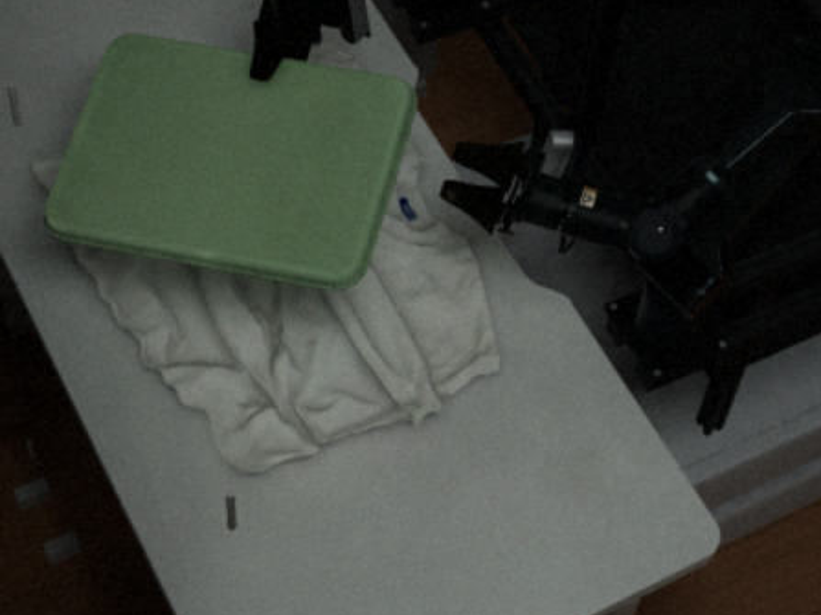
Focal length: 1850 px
Along its longest axis, how long is the green tray?
A) 0.71 metres B) 0.37 metres C) 0.10 metres D) 0.19 metres

B) 0.37 metres

Tell me how far into the scene the green tray sits, measured from the camera.
A) 1.37 metres B) 2.91 metres C) 1.99 metres

C) 1.99 metres

